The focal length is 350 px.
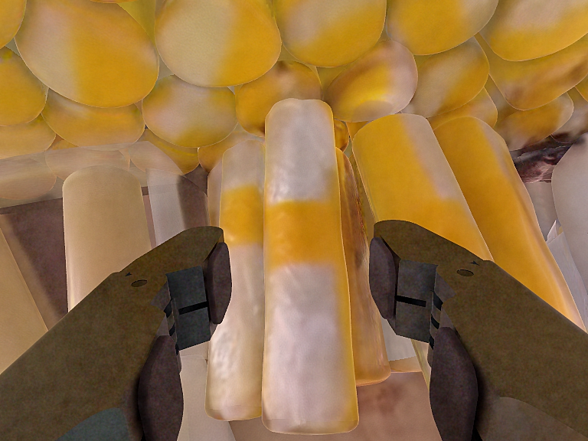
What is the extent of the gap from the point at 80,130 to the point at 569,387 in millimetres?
379

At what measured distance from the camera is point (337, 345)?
21.3 centimetres

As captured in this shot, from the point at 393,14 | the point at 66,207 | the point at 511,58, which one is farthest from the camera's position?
the point at 66,207

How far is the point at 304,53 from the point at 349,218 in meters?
0.144

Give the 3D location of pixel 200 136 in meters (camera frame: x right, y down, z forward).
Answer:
(-0.093, -0.084, 0.349)

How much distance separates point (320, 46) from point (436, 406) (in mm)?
264

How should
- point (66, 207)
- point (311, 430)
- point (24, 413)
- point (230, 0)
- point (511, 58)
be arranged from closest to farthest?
point (24, 413)
point (311, 430)
point (230, 0)
point (511, 58)
point (66, 207)

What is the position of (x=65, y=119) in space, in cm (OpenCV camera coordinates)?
(-20.5, -9.1, 31.2)

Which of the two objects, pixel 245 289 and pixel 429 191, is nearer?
pixel 429 191

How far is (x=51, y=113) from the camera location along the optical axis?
0.307 m

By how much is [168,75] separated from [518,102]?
0.342 m

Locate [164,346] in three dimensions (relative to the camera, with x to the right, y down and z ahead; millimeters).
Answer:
(-33, 32, 89)

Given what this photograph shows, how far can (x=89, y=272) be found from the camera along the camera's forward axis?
0.316 meters

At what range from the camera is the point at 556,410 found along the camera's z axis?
6.2cm

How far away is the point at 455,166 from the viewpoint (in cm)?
34.9

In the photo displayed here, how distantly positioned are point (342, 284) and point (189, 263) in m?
0.128

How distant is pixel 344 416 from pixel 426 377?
6.0 centimetres

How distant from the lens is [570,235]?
332mm

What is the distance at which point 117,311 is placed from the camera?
0.098m

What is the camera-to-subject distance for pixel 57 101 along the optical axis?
0.978 ft

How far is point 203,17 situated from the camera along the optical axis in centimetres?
23.7

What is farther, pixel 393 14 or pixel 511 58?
pixel 511 58

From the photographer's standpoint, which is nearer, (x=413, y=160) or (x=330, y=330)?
(x=330, y=330)
